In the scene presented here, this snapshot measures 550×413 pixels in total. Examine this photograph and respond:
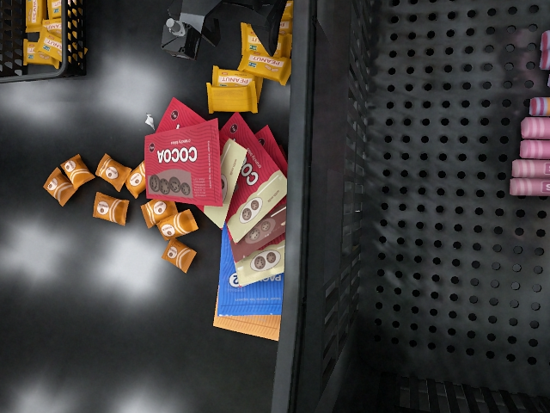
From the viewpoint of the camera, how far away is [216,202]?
0.506 m

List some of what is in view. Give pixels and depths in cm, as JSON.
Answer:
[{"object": "black plastic basket", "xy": [40, 70], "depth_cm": 66.9}, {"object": "large black plastic crate", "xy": [320, 317], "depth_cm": 28.6}, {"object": "candy roll", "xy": [524, 172], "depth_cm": 44.1}, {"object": "red pouch", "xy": [191, 151], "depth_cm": 53.3}, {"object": "yellow snack packet", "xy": [252, 60], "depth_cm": 54.7}, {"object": "orange snack", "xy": [176, 249], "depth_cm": 58.7}]

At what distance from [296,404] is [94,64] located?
60.5 centimetres

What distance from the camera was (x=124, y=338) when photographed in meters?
0.636

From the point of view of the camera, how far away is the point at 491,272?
47.1 centimetres

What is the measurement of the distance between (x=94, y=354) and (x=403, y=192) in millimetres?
534

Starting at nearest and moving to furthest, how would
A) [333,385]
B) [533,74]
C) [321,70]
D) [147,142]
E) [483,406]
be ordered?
[321,70] < [333,385] < [533,74] < [483,406] < [147,142]

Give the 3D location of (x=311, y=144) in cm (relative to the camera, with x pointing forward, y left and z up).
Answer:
(25.1, -2.2, 3.8)

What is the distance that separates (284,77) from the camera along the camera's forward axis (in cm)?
53.7

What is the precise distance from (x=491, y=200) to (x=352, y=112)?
0.207 meters

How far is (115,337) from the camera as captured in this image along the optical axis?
0.640 metres

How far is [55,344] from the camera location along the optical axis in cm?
67.6

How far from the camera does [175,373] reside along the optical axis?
61.0cm

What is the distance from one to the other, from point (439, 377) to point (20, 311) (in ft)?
2.176

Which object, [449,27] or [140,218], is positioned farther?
[140,218]

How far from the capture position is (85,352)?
65.8 centimetres

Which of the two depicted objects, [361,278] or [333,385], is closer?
[333,385]

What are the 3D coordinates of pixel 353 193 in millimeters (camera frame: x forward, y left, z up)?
(423, -81, 14)
